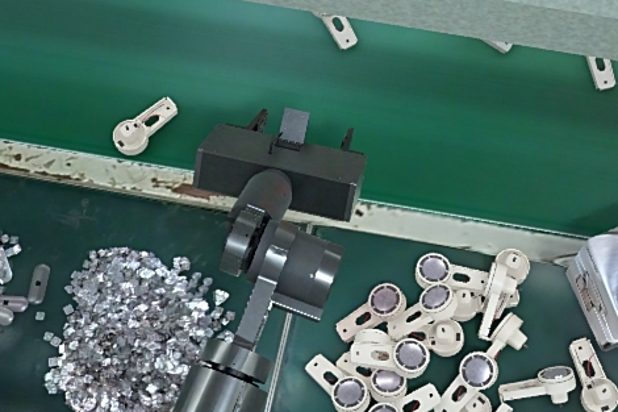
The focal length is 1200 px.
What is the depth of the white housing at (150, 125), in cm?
155.5
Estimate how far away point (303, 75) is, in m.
1.647
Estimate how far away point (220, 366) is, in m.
1.025
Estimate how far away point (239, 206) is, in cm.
110.3
